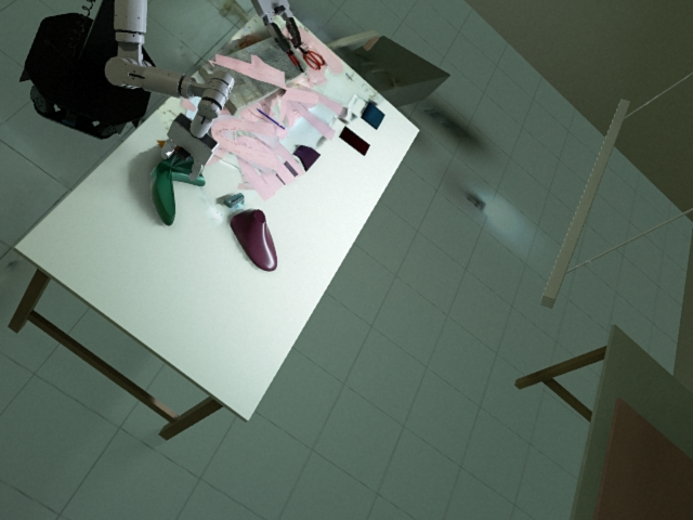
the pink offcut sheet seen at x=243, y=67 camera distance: 9 feet
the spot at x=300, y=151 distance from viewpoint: 9 feet
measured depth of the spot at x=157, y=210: 8 feet
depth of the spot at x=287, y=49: 10 feet
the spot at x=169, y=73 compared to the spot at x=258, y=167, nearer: the spot at x=169, y=73
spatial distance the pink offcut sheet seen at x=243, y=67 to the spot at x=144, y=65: 2 feet
